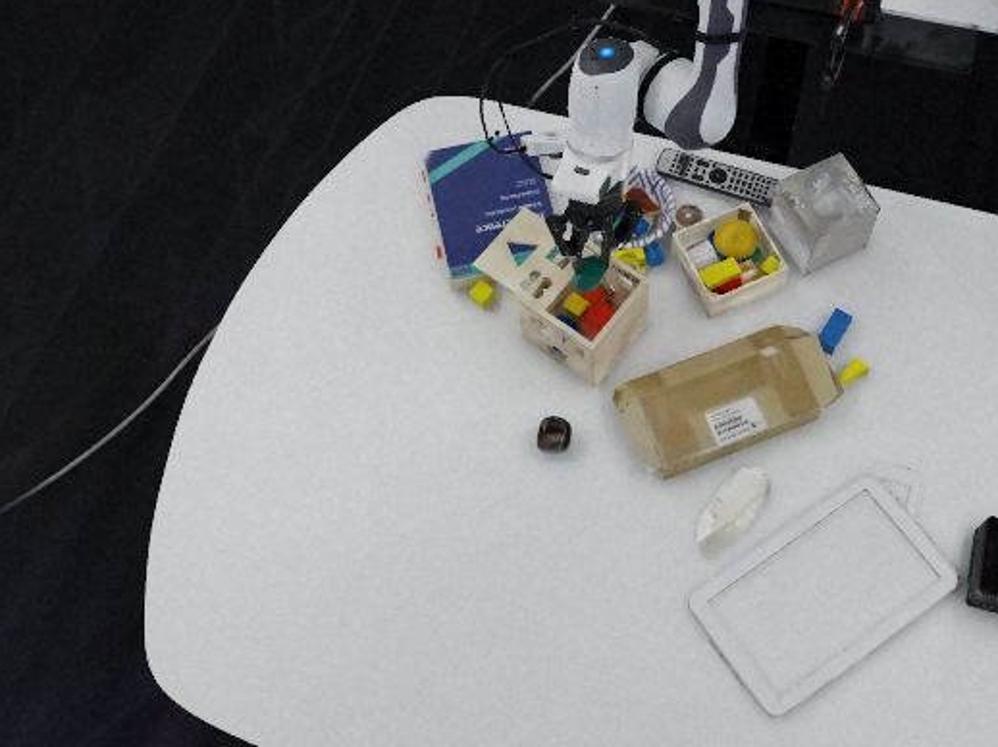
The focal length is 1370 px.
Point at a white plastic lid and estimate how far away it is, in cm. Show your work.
Location: (860, 547)
Edges: (724, 664), (918, 523)
Span in pixels = √((918 - 724)² + (664 - 523)²) = 240 px
True span ≈ 34.1 cm
Depth = focal length · true span / span in pixels = 1370 · 34.1 / 240 = 194.7 cm
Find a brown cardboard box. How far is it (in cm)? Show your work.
Location: (769, 382)
Edges: (629, 436), (826, 358)
Span in pixels = √((826 - 629)² + (436 - 358)²) = 212 px
True span ≈ 31.3 cm
Depth = focal length · true span / span in pixels = 1370 · 31.3 / 212 = 202.3 cm
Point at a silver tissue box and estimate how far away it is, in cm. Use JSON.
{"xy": [821, 235], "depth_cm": 202.1}
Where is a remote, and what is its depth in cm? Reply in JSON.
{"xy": [673, 168], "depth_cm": 221.4}
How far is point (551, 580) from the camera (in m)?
1.940
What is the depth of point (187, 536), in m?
2.001
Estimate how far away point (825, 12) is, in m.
2.168
